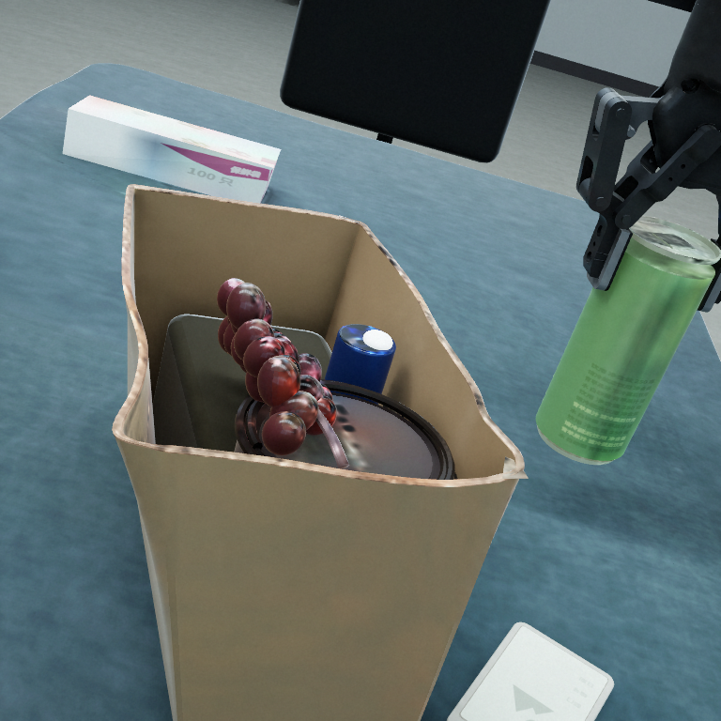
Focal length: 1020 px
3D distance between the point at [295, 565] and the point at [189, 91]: 96.3cm
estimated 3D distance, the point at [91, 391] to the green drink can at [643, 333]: 33.0cm
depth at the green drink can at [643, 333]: 56.5cm
